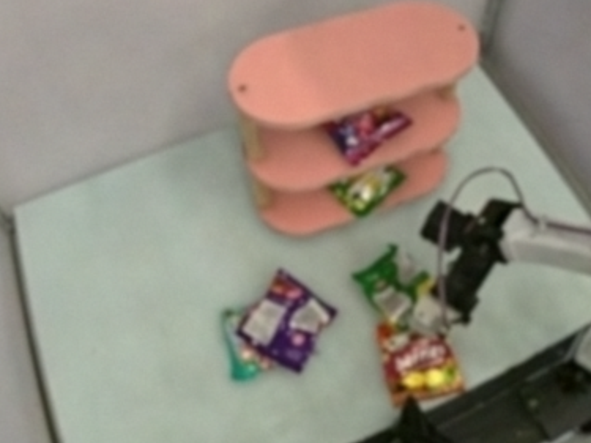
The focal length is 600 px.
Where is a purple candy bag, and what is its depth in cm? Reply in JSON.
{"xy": [297, 330], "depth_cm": 99.5}
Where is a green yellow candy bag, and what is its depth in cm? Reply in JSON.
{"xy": [401, 294], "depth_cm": 103.5}
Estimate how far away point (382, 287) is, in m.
1.05
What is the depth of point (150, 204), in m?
1.19
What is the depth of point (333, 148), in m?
1.01
